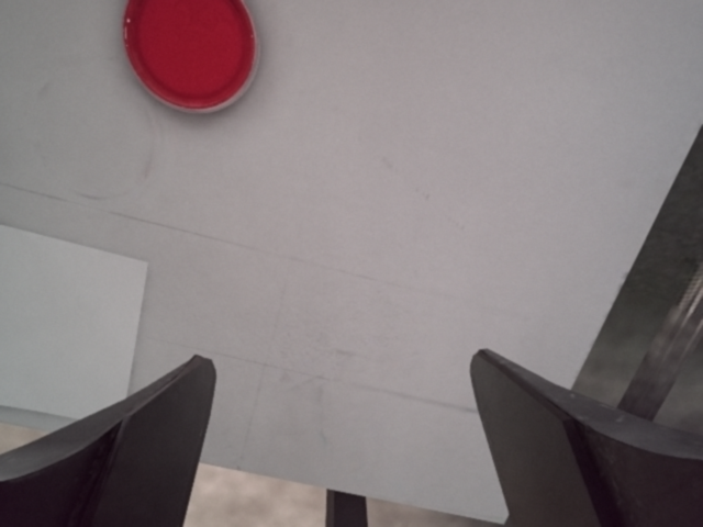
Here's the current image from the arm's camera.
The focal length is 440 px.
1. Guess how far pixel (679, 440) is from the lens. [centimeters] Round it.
Roughly 7 centimeters from the viewpoint.
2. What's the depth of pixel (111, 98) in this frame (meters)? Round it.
Pixel (111, 98) sits about 0.28 meters away.
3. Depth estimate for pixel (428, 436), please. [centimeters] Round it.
That's 37 centimeters.
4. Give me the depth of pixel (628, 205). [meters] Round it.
Estimated at 0.32 meters.
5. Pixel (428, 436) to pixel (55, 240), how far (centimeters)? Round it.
My estimate is 33 centimeters.
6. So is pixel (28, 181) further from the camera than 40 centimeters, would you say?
Nope.
